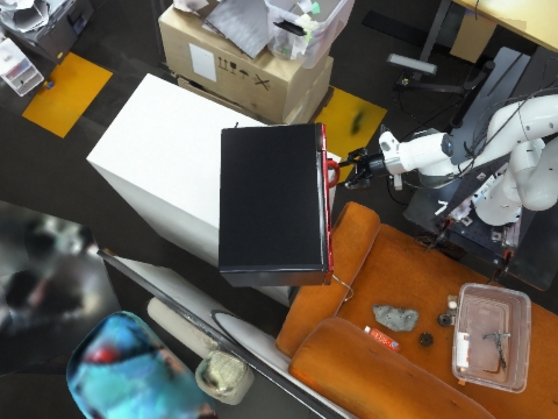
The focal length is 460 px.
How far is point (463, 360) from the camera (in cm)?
195.7
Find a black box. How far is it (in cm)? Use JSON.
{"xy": [265, 241], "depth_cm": 136.1}
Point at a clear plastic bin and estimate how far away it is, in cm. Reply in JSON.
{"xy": [476, 318], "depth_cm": 204.2}
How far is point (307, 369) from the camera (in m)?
1.676
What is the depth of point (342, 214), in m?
2.165
